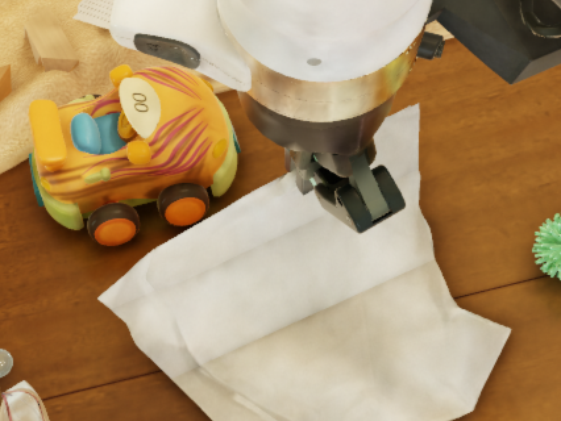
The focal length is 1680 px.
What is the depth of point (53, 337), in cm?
98.2
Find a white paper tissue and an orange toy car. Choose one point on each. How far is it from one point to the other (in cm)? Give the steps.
White paper tissue: pixel (271, 279), depth ≈ 94.2 cm
Orange toy car: pixel (98, 171), depth ≈ 98.3 cm
Gap in the image plane ≈ 11.9 cm
Depth gap = 98.3 - 94.2 = 4.1 cm
Total distance = √(gap in the image plane² + depth gap²) = √(11.9² + 4.1²) = 12.6 cm
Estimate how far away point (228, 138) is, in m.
1.003
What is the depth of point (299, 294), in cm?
94.7
